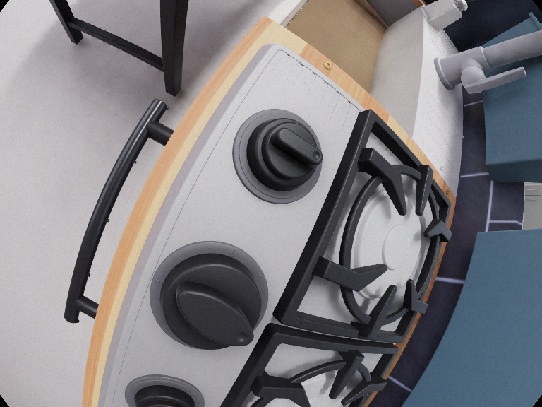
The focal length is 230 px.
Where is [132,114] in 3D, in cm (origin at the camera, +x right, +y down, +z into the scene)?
(-39.5, -25.2, 53.4)

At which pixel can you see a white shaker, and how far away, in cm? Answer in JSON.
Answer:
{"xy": [446, 16], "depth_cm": 18.8}

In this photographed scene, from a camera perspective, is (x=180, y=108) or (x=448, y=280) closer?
(x=448, y=280)

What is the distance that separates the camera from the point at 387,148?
144mm

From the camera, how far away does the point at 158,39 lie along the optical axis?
54.2 cm

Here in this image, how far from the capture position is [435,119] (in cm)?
19.5

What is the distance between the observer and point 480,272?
13.0 cm

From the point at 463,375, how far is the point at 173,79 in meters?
0.705

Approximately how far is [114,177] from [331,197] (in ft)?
0.484

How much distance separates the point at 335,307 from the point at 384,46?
407mm

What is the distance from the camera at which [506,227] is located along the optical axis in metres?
0.142

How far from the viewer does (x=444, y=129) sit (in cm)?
20.4

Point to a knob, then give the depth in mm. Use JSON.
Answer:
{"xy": [209, 288], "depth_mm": 86}

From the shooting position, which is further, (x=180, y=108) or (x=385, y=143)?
(x=180, y=108)

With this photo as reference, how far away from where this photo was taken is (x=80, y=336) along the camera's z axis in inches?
18.11

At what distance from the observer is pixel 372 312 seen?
0.409 ft

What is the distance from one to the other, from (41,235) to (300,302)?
0.764 meters

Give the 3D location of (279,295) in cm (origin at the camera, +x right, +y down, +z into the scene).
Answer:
(0.5, 4.8, 11.5)

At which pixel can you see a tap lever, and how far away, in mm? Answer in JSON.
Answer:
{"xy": [470, 74], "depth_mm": 158}

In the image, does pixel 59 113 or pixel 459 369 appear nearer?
pixel 459 369
